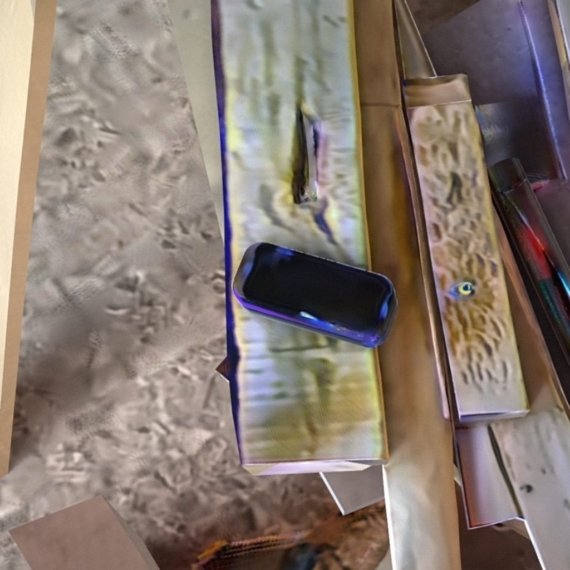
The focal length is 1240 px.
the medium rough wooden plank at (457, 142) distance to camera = 104.4 centimeters.
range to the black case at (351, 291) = 93.5 centimeters.
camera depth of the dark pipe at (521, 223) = 105.5 centimeters.
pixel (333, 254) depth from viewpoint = 97.3 centimeters.
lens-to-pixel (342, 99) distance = 101.5 centimeters.
